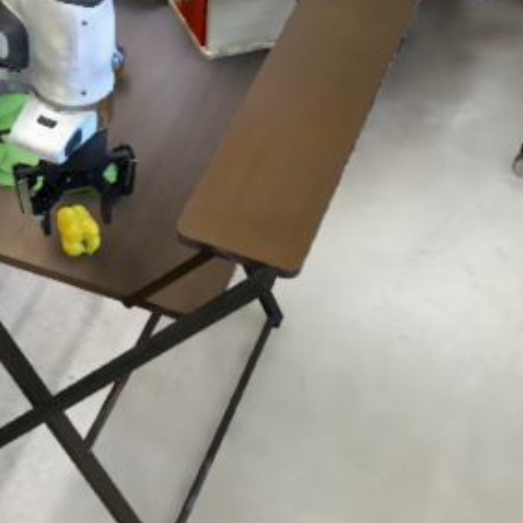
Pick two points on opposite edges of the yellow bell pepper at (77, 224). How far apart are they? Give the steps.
Physical span ≈ 5.8 cm
Endpoints: (75, 206), (81, 251)
Span in pixels = √((81 - 75)² + (251 - 206)²) = 45 px
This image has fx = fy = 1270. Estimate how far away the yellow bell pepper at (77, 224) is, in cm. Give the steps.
Distance from the camera = focal length · physical span / span in pixels = 1270 · 5.8 / 45 = 163.7 cm
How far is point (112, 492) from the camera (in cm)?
191.8
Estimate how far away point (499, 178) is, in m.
2.747
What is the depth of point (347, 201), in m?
2.656
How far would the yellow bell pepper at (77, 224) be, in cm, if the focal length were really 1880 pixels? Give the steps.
Distance from the camera = focal length · physical span / span in pixels = 1880 · 5.8 / 45 = 242.3 cm
